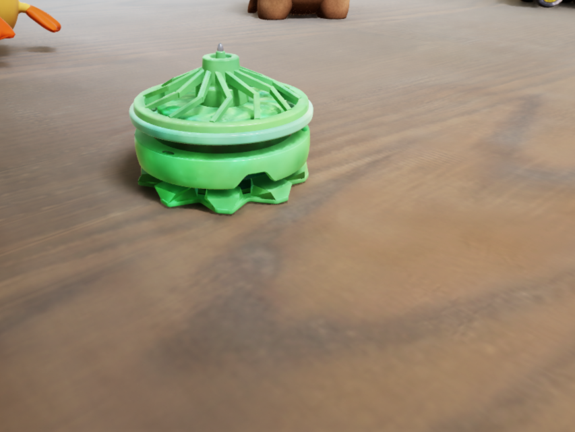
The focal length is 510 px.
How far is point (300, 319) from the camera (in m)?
0.097
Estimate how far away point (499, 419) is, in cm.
7.8
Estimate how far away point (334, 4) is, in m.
0.436
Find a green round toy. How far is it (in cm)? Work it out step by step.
Position in the image: (222, 111)
Edges: (131, 122), (309, 135)
Apparent span = sqrt((309 - 131)^2 + (135 - 122)^2) = 178 px
Physical span ≈ 4.8 cm
Depth = focal length * physical span / apparent span = 510 * 4.8 / 178 = 13.8 cm
